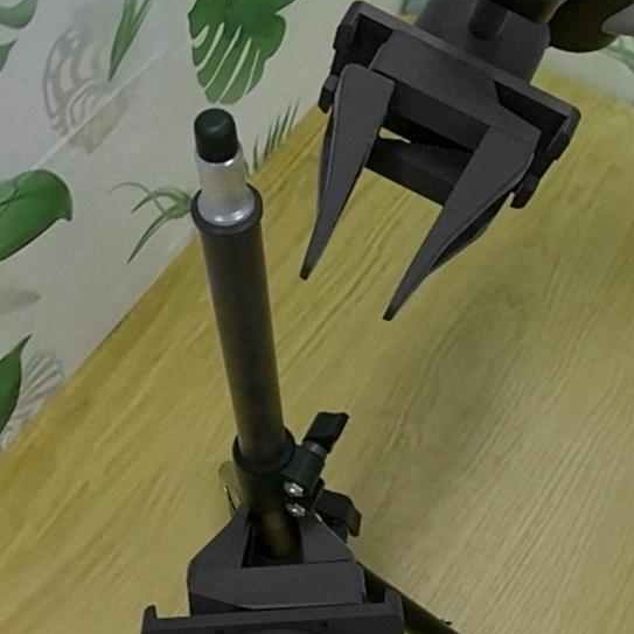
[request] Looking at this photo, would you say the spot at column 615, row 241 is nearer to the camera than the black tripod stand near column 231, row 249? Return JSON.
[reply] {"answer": false}
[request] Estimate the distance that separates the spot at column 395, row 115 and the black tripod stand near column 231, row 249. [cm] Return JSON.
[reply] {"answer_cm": 17.6}
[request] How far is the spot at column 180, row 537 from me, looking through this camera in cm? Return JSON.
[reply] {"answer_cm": 71.4}
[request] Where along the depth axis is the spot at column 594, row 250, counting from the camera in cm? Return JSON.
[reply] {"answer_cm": 84.2}
